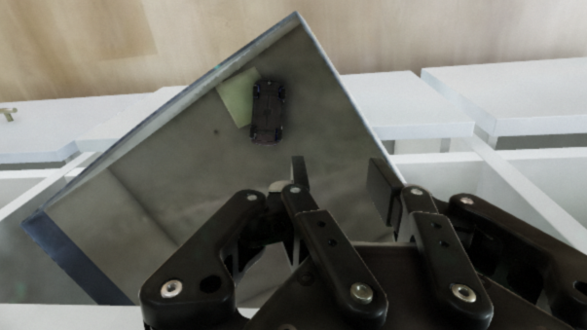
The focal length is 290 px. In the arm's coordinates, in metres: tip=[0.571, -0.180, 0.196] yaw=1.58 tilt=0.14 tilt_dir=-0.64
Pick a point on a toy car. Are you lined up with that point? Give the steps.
Toy car: pixel (263, 92)
Spot straight below the gripper: (325, 94)
Error right in the image ≈ -0.064 m
Error up in the image ≈ 0.003 m
Image right, in the arm's axes = (cos(yaw), sin(yaw)) = (cos(1.58), sin(1.58)) = (-0.009, 1.000)
Image up, in the arm's axes = (-sin(yaw), cos(yaw)) = (-1.000, -0.009)
Move = error right × image right + error up × image up = -0.064 × (-0.009, 1.000) + 0.003 × (-1.000, -0.009) = (-0.002, -0.064) m
New position = tip + move = (0.571, -0.180) + (-0.002, -0.064) = (0.569, -0.244) m
Length of the move = √((-0.002)² + (-0.064)²) = 0.064 m
Lined up (within 0.02 m)? 0.064 ≥ 0.02, so no
